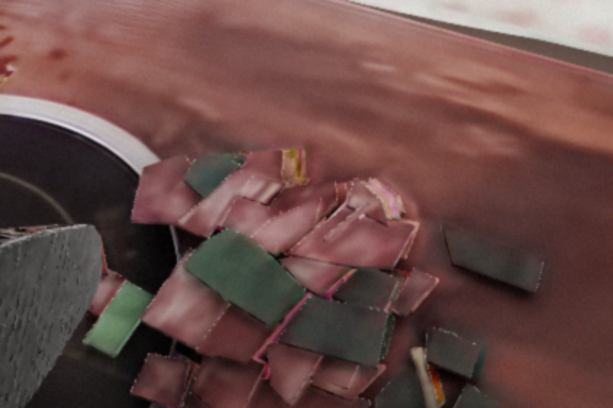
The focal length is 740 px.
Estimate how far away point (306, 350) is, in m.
0.35
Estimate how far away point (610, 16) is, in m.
0.61
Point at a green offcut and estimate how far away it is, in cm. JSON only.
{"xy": [232, 279], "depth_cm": 36.5}
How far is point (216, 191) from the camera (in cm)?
40.1
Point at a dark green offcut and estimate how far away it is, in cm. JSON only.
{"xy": [342, 332], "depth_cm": 35.4}
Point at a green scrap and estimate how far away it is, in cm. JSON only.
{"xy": [121, 320], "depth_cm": 37.1}
